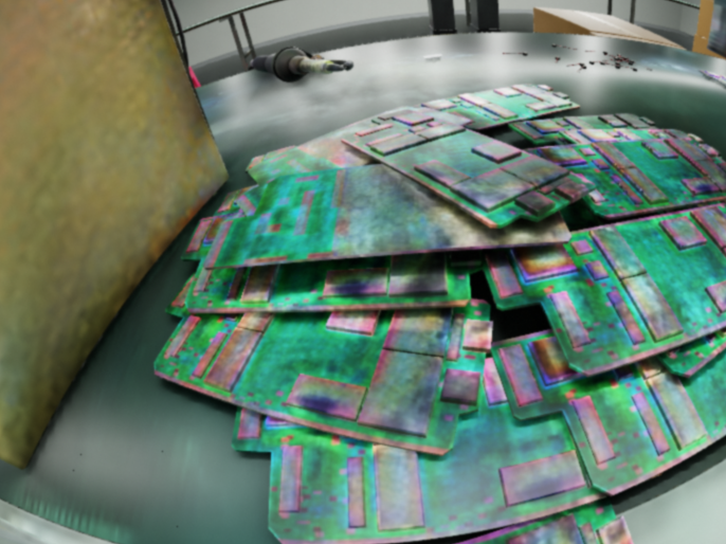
Question: depth of the surface at <582, 232>
In millimetres, please.
Answer: 83 mm

Question: depth of the surface at <37, 295>
In millimetres, please.
Answer: 76 mm

Question: depth of the piled circuit board at <616, 170>
In millimetres, please.
Answer: 94 mm

